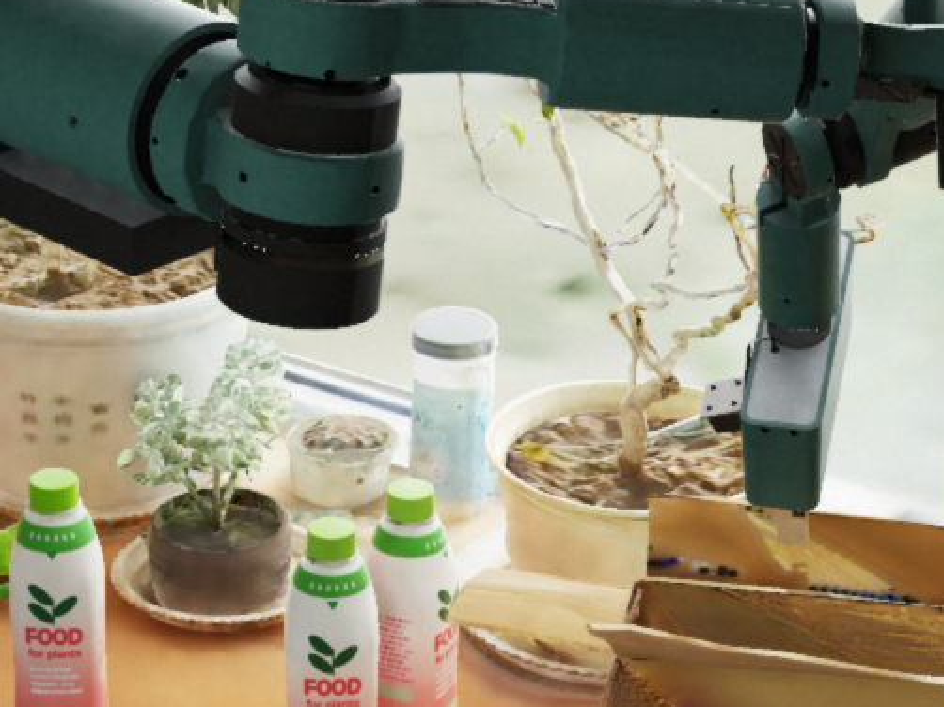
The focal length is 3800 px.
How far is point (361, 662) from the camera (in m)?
2.418
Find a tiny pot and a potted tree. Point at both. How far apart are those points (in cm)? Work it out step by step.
Tiny pot: at (333, 454), depth ≈ 287.0 cm
Potted tree: at (553, 452), depth ≈ 264.8 cm
Offset in the image plane ≈ 19.0 cm
Depth offset = 287.0 - 264.8 = 22.2 cm
Straight-line distance = √(offset in the image plane² + depth offset²) = √(19.0² + 22.2²) = 29.2 cm
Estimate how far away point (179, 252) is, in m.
1.765
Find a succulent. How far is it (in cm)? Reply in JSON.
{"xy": [200, 542], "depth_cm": 266.3}
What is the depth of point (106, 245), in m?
1.751
